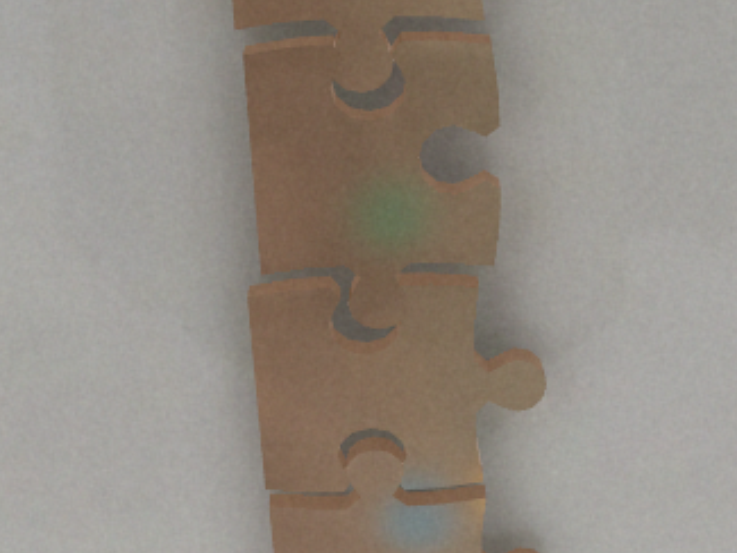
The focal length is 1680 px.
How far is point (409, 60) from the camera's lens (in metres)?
0.12

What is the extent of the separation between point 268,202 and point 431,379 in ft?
0.06

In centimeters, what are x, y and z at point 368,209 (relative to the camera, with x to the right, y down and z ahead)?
(0.0, -0.5, 12.2)

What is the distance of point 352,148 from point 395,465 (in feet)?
0.09

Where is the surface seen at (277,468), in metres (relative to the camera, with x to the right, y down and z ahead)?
(-0.007, 0.015, 0.133)

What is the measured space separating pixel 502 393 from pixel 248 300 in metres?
0.02

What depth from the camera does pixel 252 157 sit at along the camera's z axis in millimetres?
120

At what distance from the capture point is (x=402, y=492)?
5.33 inches

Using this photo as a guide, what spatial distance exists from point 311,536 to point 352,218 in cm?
2.9

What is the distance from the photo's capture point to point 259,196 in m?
0.12

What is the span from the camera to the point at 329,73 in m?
0.12

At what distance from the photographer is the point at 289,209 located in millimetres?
122

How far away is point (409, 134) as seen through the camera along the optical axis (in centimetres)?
12.0

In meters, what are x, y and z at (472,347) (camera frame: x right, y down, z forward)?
(0.008, 0.005, 0.128)

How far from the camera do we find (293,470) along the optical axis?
13.3 centimetres

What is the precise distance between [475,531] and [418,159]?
3.3cm

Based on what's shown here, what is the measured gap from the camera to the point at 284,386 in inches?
5.09
